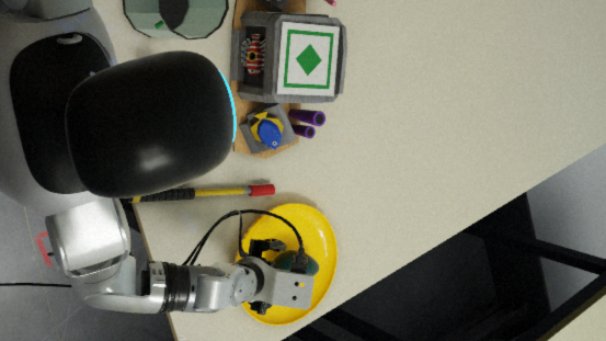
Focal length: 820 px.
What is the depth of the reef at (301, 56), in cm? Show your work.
Real size ≈ 17.7 cm
Opposite edges: (230, 53), (346, 58)
Size in pixels = √((346 − 230)² + (58 − 53)²) = 116 px
Depth = focal length × real size ÷ size in pixels = 820 × 17.7 ÷ 116 = 125.1 cm
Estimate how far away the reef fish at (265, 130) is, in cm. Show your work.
Real size ≈ 4.4 cm
Opposite edges: (260, 141), (273, 117)
Size in pixels = √((273 − 260)² + (141 − 117)²) = 27 px
Depth = focal length × real size ÷ size in pixels = 820 × 4.4 ÷ 27 = 133.6 cm
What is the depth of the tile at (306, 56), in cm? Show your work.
Real size ≈ 10.4 cm
Opposite edges: (304, 95), (309, 24)
Size in pixels = √((309 − 304)² + (95 − 24)²) = 71 px
Depth = focal length × real size ÷ size in pixels = 820 × 10.4 ÷ 71 = 120.1 cm
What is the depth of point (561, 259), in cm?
204.0
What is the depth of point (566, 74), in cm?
169.4
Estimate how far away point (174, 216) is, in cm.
123.7
